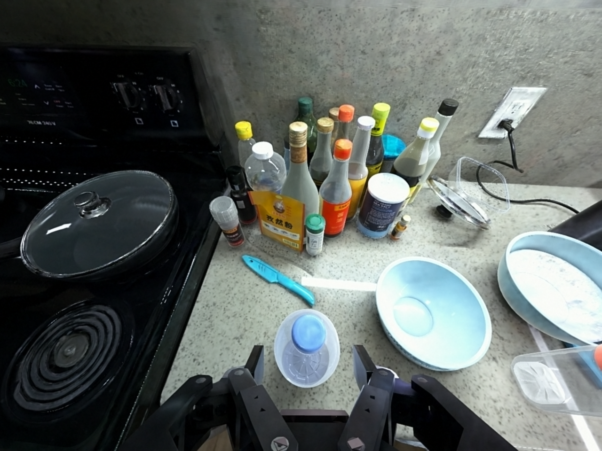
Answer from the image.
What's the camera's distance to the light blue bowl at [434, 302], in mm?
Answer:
about 444 mm
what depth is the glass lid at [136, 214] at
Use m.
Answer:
about 0.420 m
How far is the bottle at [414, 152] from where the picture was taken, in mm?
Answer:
about 444 mm
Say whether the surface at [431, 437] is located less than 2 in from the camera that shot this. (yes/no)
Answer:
no
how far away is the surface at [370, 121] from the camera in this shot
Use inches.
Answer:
about 15.3 in
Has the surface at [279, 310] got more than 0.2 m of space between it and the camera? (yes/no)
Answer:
yes
